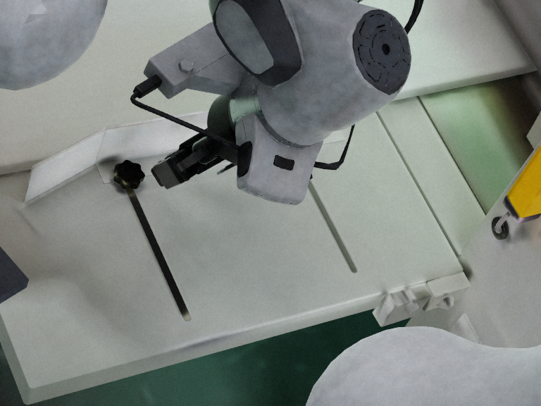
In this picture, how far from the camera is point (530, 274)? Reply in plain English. Approximately 1.49 metres.
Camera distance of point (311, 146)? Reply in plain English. It's 1.31 metres away.
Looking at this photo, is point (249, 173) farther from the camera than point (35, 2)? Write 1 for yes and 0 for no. 1
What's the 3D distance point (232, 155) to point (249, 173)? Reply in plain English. The distance is about 0.08 metres.
